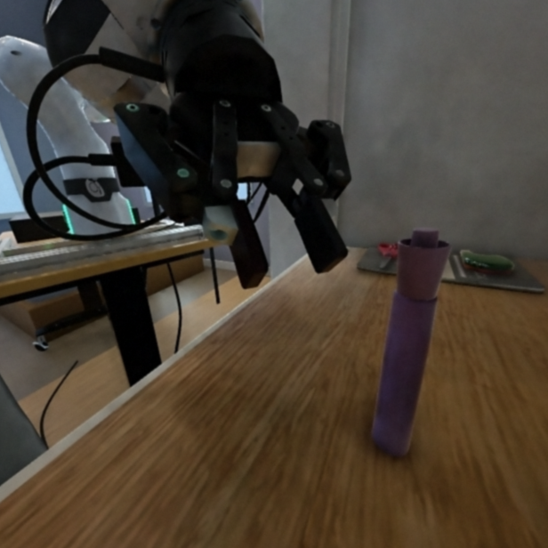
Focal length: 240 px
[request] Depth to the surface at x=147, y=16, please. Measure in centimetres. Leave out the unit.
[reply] 14.3
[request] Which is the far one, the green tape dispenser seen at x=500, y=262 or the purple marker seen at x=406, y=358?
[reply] green tape dispenser
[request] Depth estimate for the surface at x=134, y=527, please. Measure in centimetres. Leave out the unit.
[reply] 10.5
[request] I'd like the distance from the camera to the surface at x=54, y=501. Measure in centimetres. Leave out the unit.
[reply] 11.2
